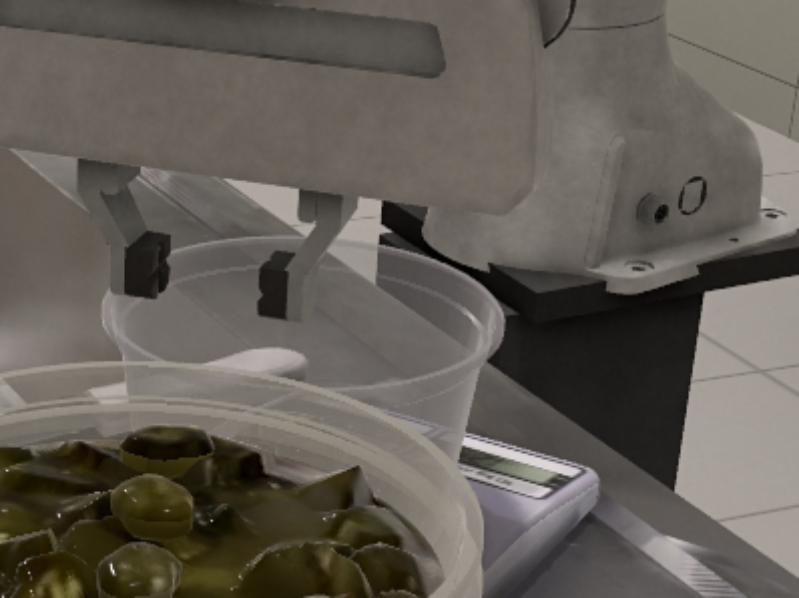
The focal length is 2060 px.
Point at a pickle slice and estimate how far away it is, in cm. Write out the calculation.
Location: (135, 588)
Edge pixels: (96, 578), (180, 578)
Span in pixels = 180 - 96 = 84 px
Actual span ~ 2.4 cm
Distance from the camera = focal length * actual span / span in pixels = 2060 * 2.4 / 84 = 58.9 cm
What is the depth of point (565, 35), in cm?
111.5
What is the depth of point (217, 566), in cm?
60.1
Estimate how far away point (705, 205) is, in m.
1.198
